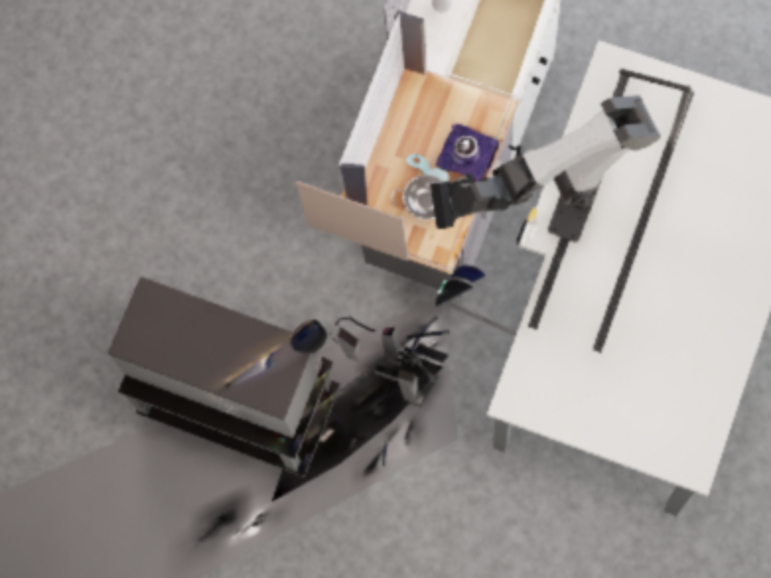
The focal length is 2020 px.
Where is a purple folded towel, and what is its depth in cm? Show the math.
Position in the image: (474, 166)
Endpoints: (444, 143), (490, 162)
Size in the image = √((490 - 444)² + (162 - 143)²) = 50 px
Actual size ≈ 10.8 cm
Distance = focal length × actual size / size in the image = 2020 × 10.8 / 50 = 436.3 cm
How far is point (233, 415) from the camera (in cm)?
438.6
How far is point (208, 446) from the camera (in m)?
4.688
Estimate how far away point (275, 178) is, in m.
4.862
